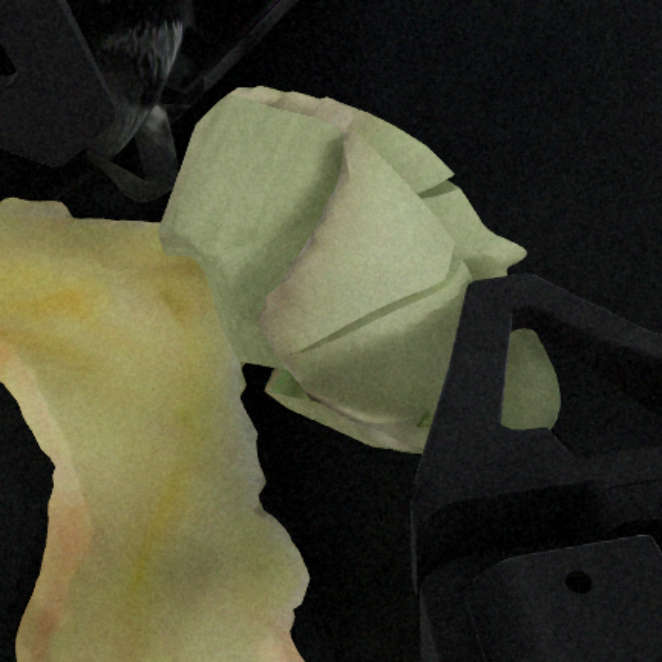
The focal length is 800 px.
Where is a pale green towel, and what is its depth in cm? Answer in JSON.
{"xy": [362, 284], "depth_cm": 16.2}
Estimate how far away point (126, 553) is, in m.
0.349
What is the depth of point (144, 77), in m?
0.393
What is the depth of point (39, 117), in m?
0.124
